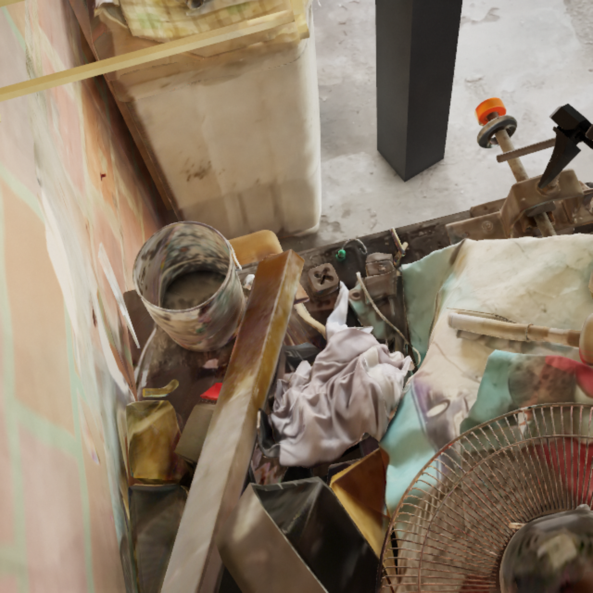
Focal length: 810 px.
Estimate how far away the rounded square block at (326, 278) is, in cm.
137.7
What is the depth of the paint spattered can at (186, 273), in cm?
138.1
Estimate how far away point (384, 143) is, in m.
2.32
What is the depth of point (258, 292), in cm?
128.7
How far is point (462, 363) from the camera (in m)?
1.11
